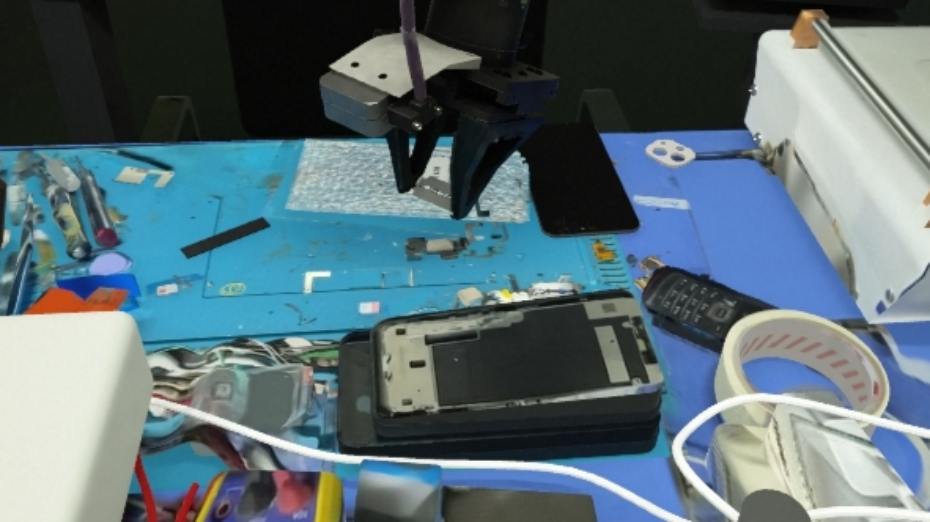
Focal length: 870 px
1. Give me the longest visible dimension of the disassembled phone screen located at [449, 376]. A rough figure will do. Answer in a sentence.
The real-world length of the disassembled phone screen located at [449, 376] comes to approximately 15 centimeters.
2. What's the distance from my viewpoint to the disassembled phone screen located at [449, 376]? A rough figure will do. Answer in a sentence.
As far as I can tell, the disassembled phone screen located at [449, 376] is 45 centimeters from the camera.
